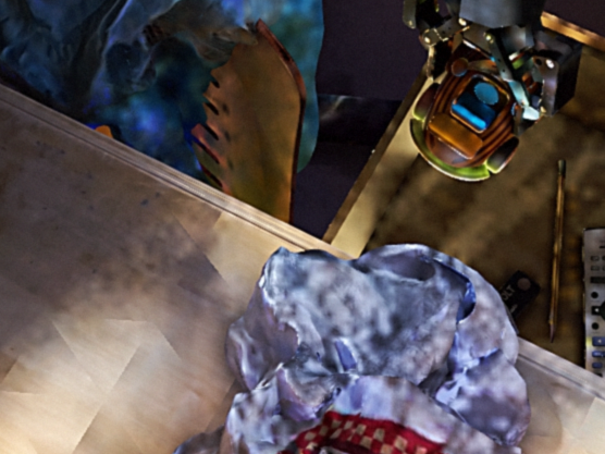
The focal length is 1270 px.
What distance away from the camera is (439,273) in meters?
0.92

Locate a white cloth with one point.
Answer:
(408, 360)

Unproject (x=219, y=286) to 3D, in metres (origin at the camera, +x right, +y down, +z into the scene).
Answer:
(-0.064, 0.046, 0.983)

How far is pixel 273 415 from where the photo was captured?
0.87 meters

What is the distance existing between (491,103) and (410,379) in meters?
0.24

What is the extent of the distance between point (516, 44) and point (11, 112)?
1.406 feet

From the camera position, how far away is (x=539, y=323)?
44.18 inches

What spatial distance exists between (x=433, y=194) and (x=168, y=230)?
11.33 inches

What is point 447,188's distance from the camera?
46.44 inches

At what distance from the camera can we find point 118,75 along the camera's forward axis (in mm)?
1097

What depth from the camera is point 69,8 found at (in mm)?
1109

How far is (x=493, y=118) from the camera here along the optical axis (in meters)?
0.98

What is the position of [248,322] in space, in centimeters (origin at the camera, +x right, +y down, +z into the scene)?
(-3.9, 6.9, 92.1)

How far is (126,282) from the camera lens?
0.99m

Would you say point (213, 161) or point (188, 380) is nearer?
point (188, 380)

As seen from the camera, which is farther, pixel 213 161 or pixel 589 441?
pixel 213 161

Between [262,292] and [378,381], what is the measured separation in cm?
10.4
